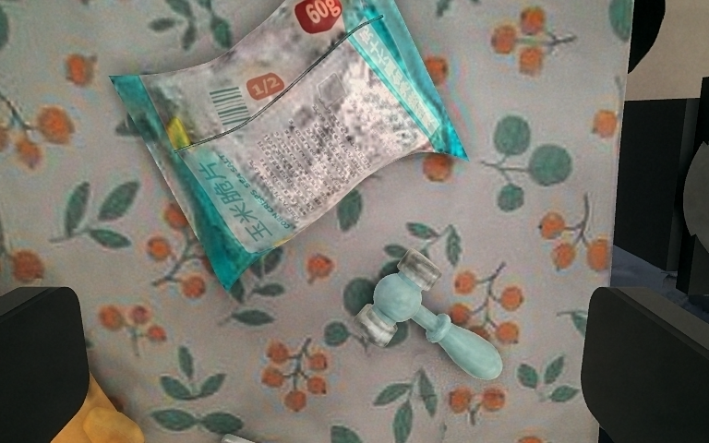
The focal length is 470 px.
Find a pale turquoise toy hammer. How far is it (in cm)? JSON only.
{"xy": [473, 350], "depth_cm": 37.7}
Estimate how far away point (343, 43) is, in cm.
31.8
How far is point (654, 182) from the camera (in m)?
0.407
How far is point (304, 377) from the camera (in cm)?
41.6
